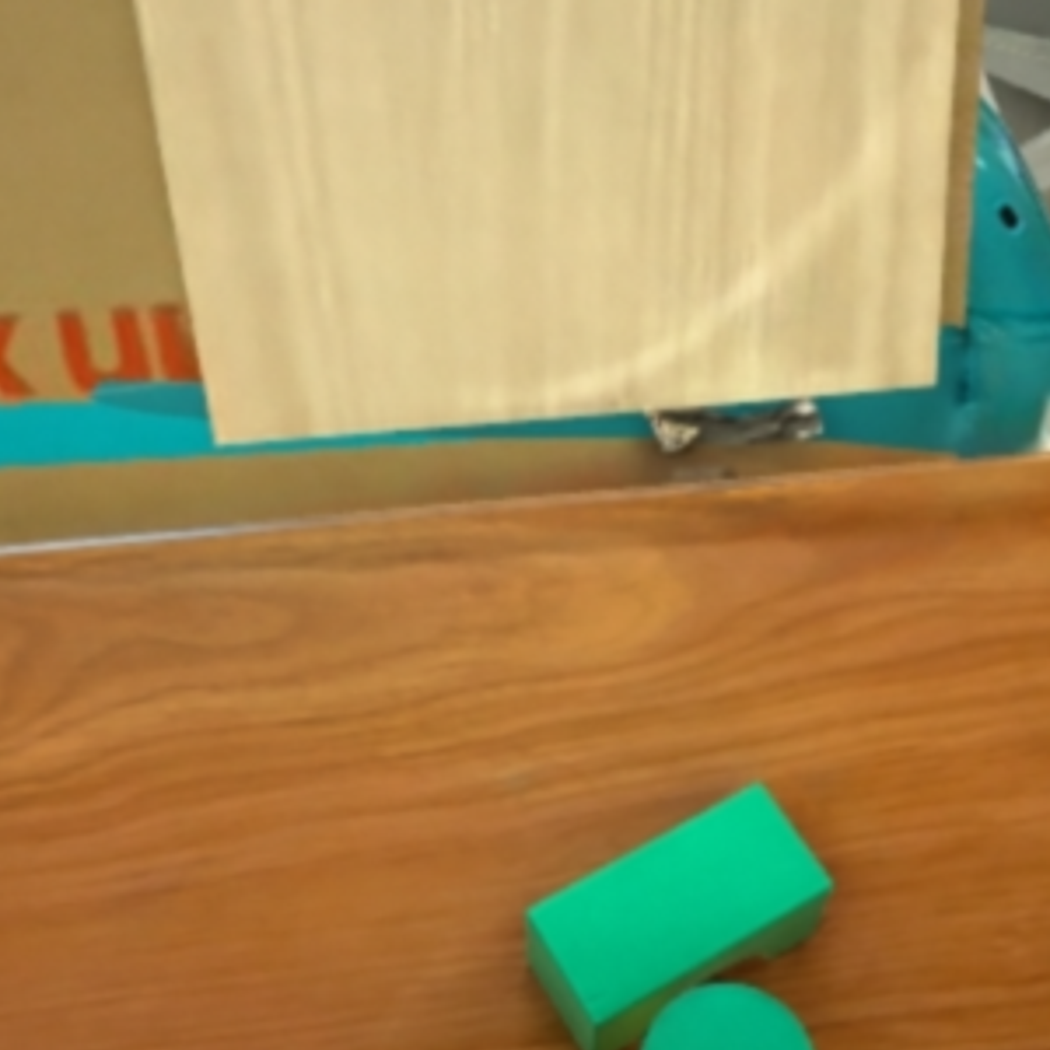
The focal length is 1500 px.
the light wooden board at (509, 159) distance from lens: 16.1 inches
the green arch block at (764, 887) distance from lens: 12.5 inches
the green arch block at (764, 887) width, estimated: 1.2 inches
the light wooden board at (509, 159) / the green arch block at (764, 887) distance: 8.5 inches
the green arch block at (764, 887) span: 2.5 inches
